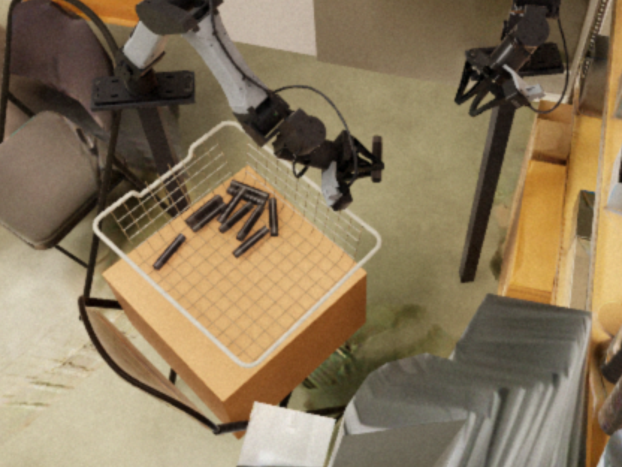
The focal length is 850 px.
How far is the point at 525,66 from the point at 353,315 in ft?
2.362

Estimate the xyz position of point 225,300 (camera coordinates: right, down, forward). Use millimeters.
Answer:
(-188, 146, 1931)

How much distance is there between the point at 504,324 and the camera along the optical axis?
1.418 metres

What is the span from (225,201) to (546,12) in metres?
0.925

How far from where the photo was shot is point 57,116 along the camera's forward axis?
8.578ft

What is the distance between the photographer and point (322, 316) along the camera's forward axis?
191.5 cm

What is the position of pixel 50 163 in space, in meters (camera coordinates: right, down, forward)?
(-0.741, -0.202, 2.532)

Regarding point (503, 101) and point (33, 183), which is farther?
point (33, 183)

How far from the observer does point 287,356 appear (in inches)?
75.69

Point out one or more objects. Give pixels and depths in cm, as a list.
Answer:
- grey folding chair (45, 44): 235.6 cm

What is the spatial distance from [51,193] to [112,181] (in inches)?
6.54

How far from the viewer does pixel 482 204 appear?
7.550 ft

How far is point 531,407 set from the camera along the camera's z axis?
1345 mm

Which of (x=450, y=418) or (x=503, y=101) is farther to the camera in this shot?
(x=503, y=101)

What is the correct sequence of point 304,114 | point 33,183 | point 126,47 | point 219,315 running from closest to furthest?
point 304,114, point 126,47, point 219,315, point 33,183

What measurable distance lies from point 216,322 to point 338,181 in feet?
1.611

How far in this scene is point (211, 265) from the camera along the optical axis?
6.483 feet

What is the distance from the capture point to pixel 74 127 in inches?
102.00
